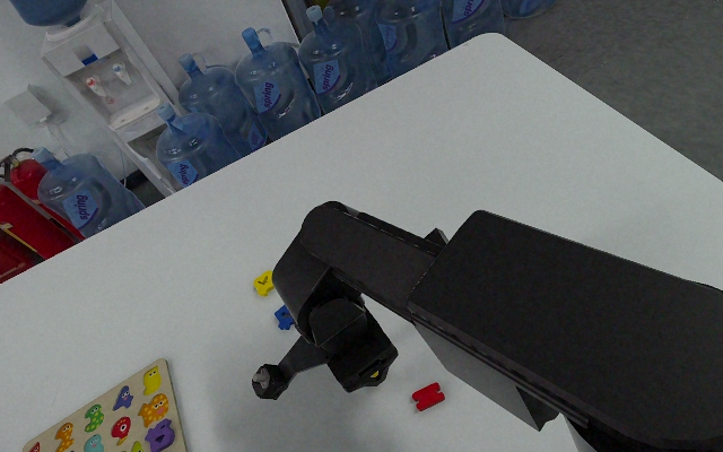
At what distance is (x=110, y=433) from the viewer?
0.635 metres

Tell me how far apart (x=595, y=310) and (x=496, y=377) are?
6.3cm

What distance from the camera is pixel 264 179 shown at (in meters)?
0.877

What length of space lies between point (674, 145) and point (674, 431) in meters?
1.742

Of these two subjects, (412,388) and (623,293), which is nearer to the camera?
(623,293)

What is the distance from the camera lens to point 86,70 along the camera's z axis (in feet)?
6.127

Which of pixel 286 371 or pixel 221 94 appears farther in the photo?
pixel 221 94

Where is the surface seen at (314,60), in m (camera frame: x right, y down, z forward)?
(-0.192, -0.679, 1.957)

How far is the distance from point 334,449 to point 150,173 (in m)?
1.944

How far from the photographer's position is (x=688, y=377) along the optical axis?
19.6 cm

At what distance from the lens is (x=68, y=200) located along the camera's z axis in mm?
1924

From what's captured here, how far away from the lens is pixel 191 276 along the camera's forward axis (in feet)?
2.556

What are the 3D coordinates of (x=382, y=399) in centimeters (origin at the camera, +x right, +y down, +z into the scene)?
(2.4, 20.2, 55.6)

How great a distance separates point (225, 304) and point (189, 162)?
1.252m

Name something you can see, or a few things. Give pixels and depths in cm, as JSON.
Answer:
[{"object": "water jug", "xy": [338, 80], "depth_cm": 201.7}]

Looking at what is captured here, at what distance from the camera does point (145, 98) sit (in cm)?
200.8

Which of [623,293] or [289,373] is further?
[289,373]

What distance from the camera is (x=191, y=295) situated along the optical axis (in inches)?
29.62
